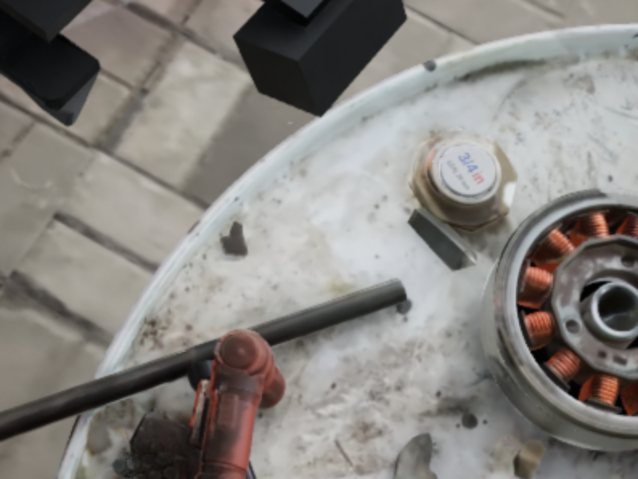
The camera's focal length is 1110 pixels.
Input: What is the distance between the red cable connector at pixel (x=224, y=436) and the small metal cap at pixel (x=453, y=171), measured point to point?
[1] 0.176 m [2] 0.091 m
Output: 1
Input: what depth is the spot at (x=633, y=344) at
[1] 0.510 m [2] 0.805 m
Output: 1
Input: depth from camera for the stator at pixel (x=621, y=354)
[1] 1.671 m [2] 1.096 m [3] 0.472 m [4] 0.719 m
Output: 3
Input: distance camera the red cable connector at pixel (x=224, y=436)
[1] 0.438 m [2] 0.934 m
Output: 1
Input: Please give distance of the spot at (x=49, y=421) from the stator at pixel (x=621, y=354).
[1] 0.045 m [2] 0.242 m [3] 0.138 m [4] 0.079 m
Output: 2
